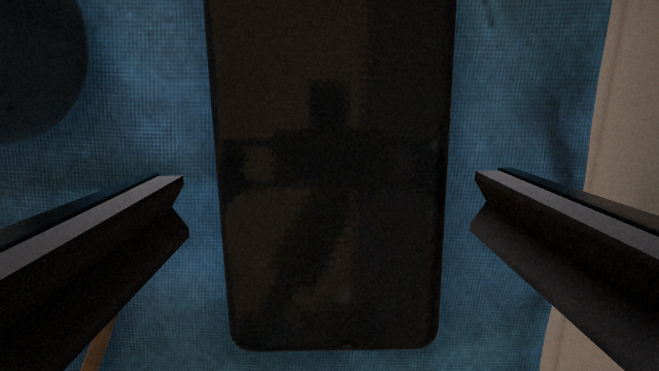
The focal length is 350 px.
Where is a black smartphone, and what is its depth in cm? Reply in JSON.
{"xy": [338, 152], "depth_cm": 12.1}
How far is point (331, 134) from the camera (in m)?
0.12
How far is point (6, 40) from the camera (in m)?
0.09
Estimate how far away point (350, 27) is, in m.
0.11
